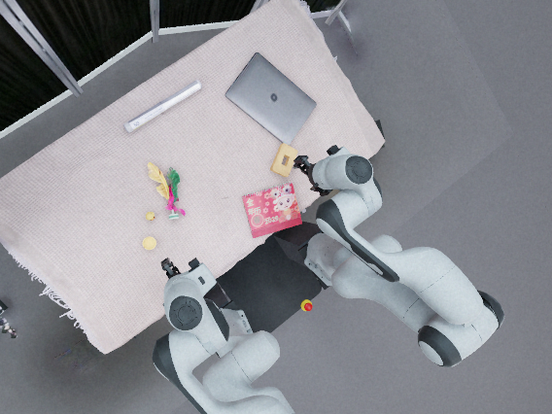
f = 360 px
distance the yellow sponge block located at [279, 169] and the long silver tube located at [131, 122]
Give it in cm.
57 cm
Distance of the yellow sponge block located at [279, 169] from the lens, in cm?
142 cm
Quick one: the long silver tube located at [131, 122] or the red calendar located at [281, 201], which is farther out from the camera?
The red calendar
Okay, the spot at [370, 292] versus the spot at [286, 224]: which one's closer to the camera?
The spot at [370, 292]
